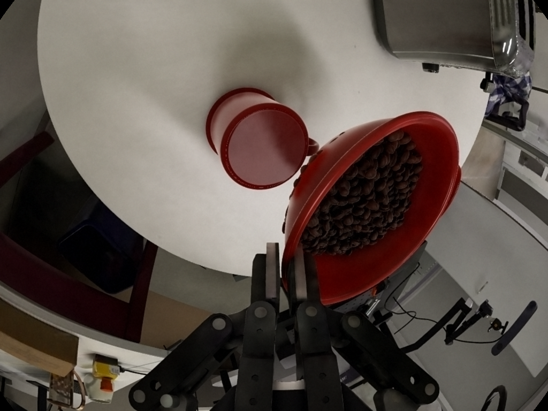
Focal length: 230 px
Is the red mug @ 246,138 more than 0.3 m from where the picture was taken? Answer yes or no.

No.

Please give distance of the red mug @ 246,138 from pixel 189,65. Tell me briefly.

I'd say 0.111 m.

Q: distance between the long cardboard box @ 59,347 and pixel 231,50? Tell me briefly.

Estimated: 0.673 m.

Is pixel 39,122 further away from the camera than the emergency stop button @ 107,365? Answer yes or no.

Yes.

The long cardboard box @ 59,347 vs pixel 231,50, which is nearer the lens? Tell me briefly.

Pixel 231,50 is the nearer one.

